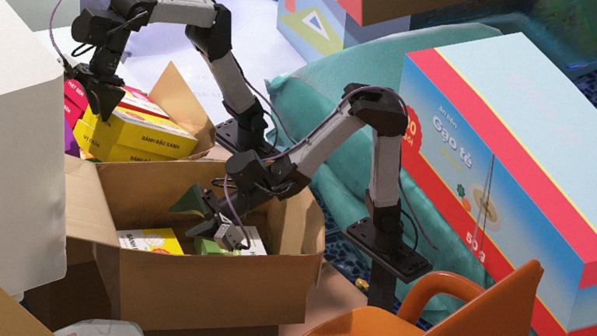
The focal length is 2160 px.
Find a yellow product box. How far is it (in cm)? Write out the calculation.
Location: (136, 134)
Edge pixels: (83, 115), (195, 145)
Span in the image = √((195 - 83)² + (145 - 115)²) = 116 px
Real span ≈ 25.4 cm
Depth = focal length × real span / span in the image = 2160 × 25.4 / 116 = 473.0 cm
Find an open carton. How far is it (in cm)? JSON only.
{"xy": [164, 95], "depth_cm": 488.7}
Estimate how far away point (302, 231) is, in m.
4.656
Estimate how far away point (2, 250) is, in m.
4.005
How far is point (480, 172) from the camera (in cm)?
465.3
